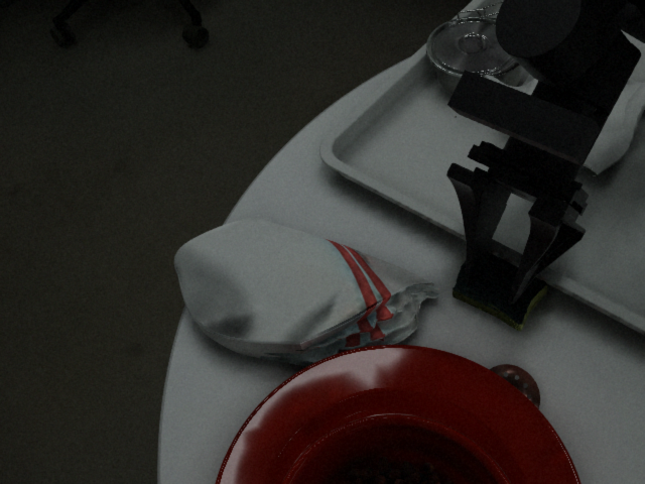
Give the 3D distance separating the office chair at (191, 32) and the white towel at (356, 292). In m, please. Return JSON. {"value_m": 1.66}
Do you think the white towel at (356, 292) or pixel (132, 363) is closer to the camera? Return JSON. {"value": "white towel at (356, 292)"}
Along the viewing direction, how far away is the office chair at (191, 32) (m)? Return JSON. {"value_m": 2.05}
Distance of pixel (347, 393) relative to pixel (76, 418) (m)? Return JSON. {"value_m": 1.02}
quick check: pixel (347, 393) or pixel (211, 20) closer to cam? Return JSON. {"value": "pixel (347, 393)"}
Depth estimate for pixel (226, 226), please. In m, please. Return JSON. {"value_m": 0.65}
In three-dimensional space, how far apart are pixel (252, 2) and pixel (132, 363) (m)? Return JSON. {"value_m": 1.25}
